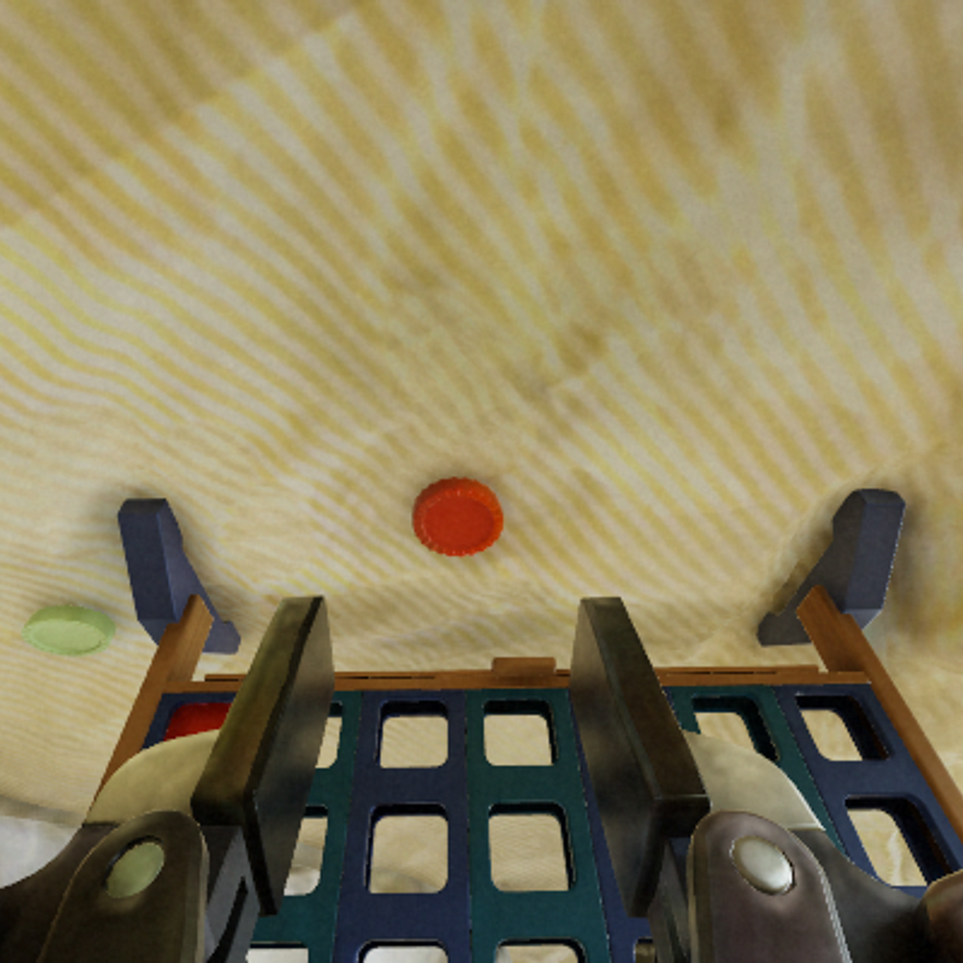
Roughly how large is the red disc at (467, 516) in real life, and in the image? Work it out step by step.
Real span ≈ 3.1 cm
Endpoints: (411, 516), (502, 516)
Span in pixels = 502 − 411 = 91 px
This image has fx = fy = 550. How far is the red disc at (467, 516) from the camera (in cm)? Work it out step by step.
Distance = focal length × real span ÷ span in pixels = 550 × 3.1 ÷ 91 = 18.7 cm
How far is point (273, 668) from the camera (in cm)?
7.6
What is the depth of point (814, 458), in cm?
17.0
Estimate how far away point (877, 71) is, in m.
0.098
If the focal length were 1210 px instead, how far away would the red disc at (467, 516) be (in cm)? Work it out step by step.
Distance = focal length × real span ÷ span in pixels = 1210 × 3.1 ÷ 91 = 41.2 cm
